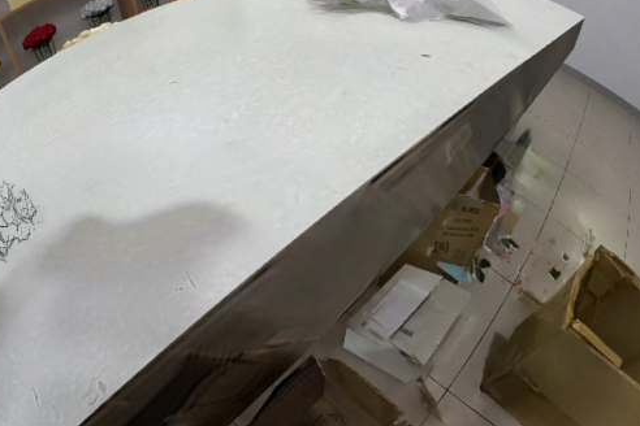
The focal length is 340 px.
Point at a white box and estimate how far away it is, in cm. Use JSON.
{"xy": [420, 299], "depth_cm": 89.4}
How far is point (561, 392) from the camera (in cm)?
61.2
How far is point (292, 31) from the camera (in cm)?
37.0
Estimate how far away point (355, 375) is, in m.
0.305
